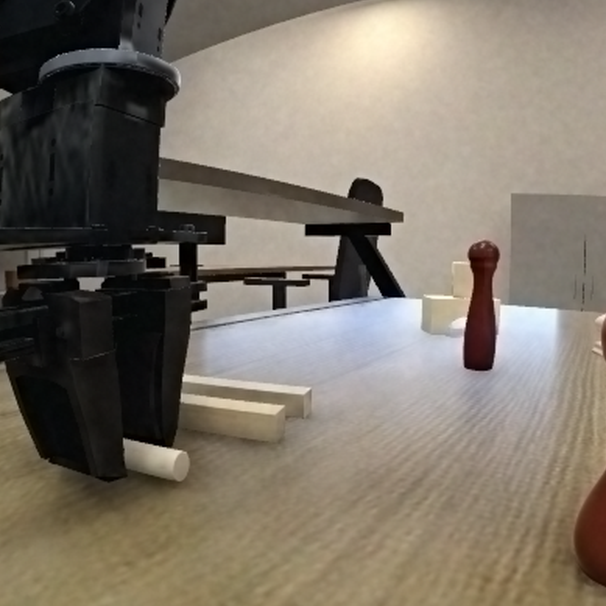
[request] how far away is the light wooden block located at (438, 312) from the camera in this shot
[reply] about 14.3 in
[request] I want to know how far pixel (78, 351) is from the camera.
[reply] about 3.7 in
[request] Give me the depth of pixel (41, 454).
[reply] about 4.3 in
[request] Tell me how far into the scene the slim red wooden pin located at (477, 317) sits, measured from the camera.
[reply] about 9.5 in
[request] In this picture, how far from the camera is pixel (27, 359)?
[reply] about 3.7 in
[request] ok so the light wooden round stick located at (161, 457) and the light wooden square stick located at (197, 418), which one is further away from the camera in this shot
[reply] the light wooden square stick
